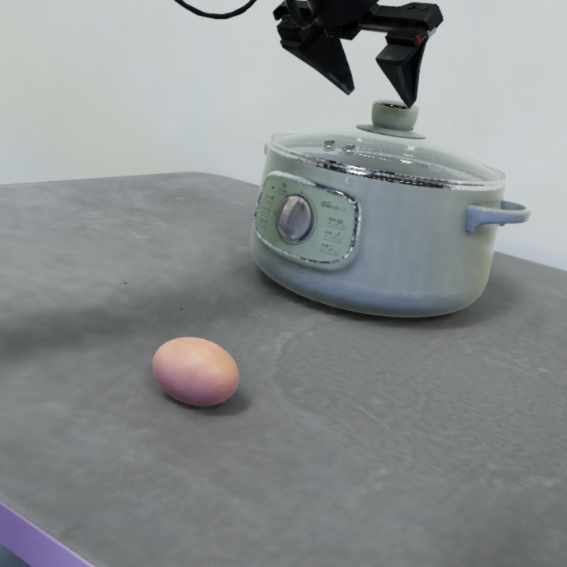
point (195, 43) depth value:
114.0 centimeters
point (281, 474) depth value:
36.4 centimeters
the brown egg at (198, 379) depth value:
39.7 centimeters
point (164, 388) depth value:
41.2 centimeters
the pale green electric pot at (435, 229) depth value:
55.7 centimeters
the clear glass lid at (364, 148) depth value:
57.6 centimeters
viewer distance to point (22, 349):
45.8 centimeters
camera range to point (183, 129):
119.7 centimeters
